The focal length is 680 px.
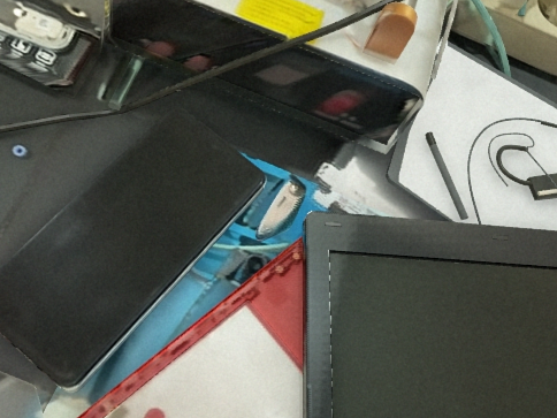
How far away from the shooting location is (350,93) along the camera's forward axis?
0.412 meters

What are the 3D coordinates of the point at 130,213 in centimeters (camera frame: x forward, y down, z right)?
(38.7, 0.3, -8.5)

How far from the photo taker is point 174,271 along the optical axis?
1.238ft

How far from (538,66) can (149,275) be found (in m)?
0.340

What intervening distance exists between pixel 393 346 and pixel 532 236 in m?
0.117

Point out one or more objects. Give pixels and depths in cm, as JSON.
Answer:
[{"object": "black smartphone", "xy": [86, 280], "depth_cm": 36.6}]

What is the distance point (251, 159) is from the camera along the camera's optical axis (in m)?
0.427

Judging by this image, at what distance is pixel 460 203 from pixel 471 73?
0.367 ft

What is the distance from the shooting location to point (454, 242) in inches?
15.87

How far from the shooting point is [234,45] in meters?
0.404

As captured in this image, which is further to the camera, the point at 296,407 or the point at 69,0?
the point at 69,0

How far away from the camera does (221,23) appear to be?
0.391 m

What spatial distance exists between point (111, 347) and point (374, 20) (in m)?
0.239

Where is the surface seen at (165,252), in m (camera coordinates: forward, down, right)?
(0.381, 0.025, -0.064)

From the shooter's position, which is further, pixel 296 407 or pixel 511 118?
pixel 511 118

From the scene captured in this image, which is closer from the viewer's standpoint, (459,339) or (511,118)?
(459,339)

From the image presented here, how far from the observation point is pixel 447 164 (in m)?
0.445

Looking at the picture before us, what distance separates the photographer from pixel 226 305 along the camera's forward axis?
1.242ft
